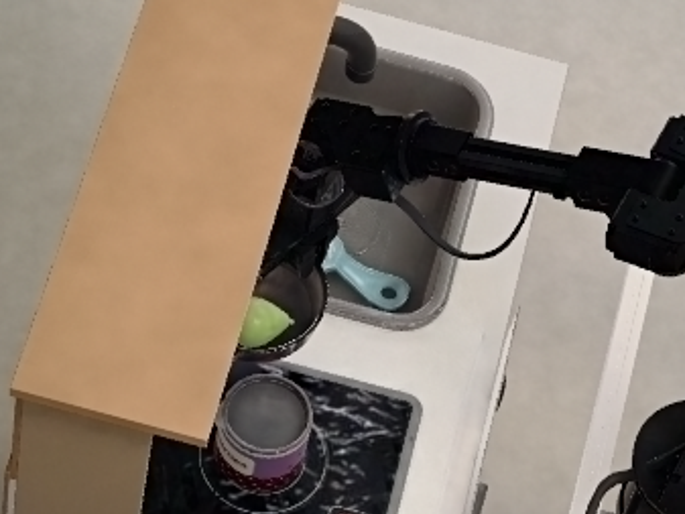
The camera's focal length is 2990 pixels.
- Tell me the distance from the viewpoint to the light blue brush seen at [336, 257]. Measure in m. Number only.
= 2.30
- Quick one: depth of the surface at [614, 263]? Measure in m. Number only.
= 3.09
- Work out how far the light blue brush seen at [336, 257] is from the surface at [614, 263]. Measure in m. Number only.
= 0.83
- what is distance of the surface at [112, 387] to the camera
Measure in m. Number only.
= 1.67
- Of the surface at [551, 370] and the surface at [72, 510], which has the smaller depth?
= surface at [72, 510]
